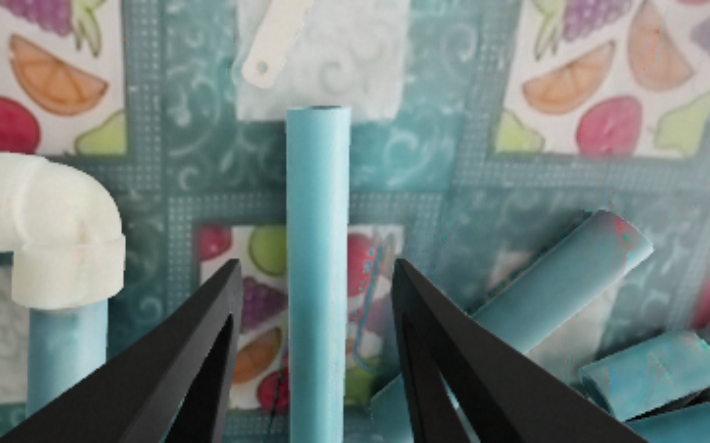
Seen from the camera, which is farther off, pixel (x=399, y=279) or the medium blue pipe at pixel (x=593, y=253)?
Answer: the medium blue pipe at pixel (x=593, y=253)
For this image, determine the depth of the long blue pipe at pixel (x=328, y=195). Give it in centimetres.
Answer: roughly 11.7 centimetres
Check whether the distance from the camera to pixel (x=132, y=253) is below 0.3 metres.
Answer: yep
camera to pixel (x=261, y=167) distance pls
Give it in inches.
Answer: roughly 5.2 inches
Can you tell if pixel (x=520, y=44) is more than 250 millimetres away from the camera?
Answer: nope
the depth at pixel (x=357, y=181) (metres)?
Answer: roughly 0.138 metres
